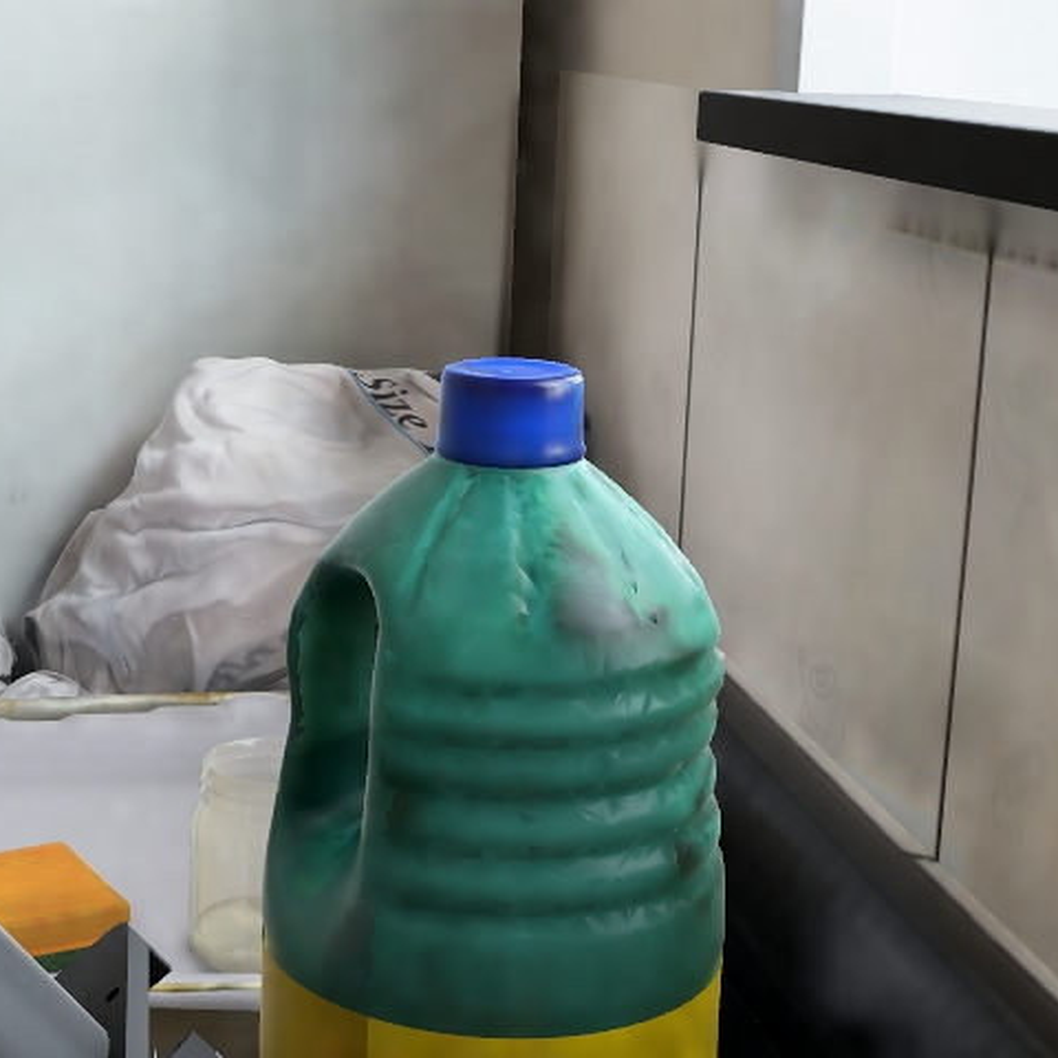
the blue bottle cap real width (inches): 1.3
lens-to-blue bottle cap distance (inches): 18.7
